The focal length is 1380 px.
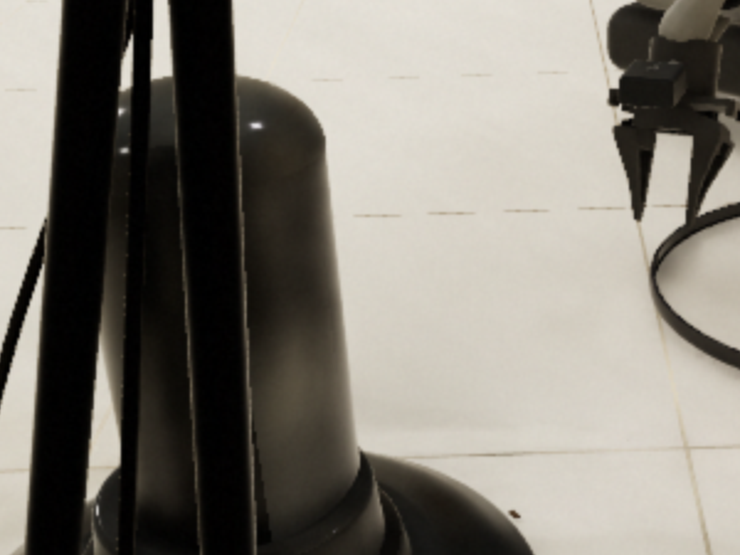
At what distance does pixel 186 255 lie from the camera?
0.58 metres

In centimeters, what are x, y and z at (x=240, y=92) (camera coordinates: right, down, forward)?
(-5.7, -8.2, 62.6)

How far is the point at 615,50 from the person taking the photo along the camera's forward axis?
4.606ft

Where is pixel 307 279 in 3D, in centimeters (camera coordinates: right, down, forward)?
(-2.8, 0.1, 63.6)

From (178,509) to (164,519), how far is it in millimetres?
13

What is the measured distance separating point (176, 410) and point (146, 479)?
50 mm

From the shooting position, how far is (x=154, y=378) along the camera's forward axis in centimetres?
63.8

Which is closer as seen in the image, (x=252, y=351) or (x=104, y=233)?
(x=104, y=233)

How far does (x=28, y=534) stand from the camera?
61.5cm

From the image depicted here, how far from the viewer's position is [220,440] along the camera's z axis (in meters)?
0.60

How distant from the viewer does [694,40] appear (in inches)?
41.73

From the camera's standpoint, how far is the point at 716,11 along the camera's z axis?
3.446 feet

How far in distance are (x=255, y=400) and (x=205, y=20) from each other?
0.594 feet

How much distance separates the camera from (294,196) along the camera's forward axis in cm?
61.8

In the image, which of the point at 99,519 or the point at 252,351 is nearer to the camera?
the point at 252,351

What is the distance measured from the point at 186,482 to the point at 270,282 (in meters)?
0.11
